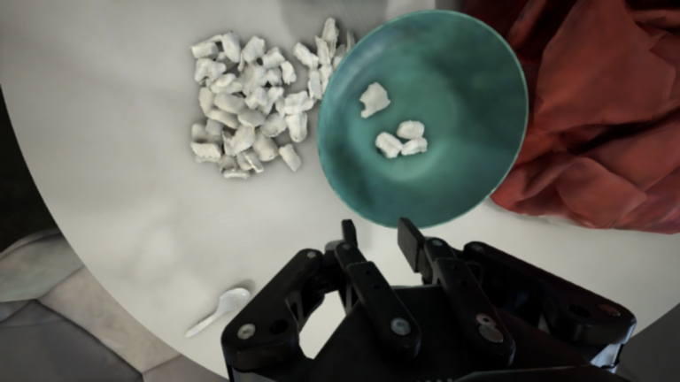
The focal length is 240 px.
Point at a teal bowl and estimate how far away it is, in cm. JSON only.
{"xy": [481, 110], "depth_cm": 22.5}
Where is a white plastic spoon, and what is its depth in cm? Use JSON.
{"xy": [235, 296], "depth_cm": 32.7}
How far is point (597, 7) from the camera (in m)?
0.166
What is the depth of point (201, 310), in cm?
33.6
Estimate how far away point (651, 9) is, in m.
0.175
